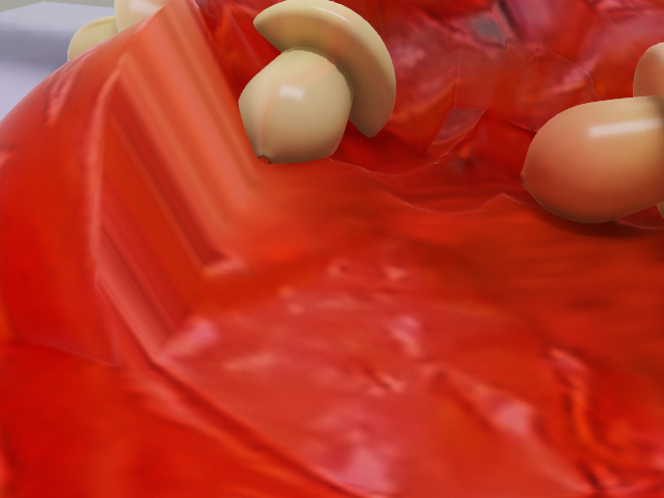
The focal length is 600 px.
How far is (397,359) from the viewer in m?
0.150

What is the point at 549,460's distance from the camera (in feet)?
0.413

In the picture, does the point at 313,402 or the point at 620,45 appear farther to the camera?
the point at 620,45

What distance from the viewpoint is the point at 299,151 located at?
219 mm

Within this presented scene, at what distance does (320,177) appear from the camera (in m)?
0.218

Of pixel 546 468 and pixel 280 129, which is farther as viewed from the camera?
pixel 280 129

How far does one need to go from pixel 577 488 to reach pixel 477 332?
0.051 meters

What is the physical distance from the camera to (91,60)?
157 millimetres

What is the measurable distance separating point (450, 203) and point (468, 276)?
5.0cm

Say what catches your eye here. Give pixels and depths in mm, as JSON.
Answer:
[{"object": "mushroom", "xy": [311, 34], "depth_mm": 229}]

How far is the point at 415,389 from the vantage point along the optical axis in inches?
5.57

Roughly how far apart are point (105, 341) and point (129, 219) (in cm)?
3.0

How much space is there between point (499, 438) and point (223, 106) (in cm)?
13.3

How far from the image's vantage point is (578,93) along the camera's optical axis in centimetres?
26.4

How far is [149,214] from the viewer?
0.146 meters

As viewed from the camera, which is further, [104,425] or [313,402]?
[313,402]

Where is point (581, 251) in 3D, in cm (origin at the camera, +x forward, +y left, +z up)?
(20.1, -8.3, -0.1)

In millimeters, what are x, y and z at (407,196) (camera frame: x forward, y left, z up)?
(232, -29, 20)
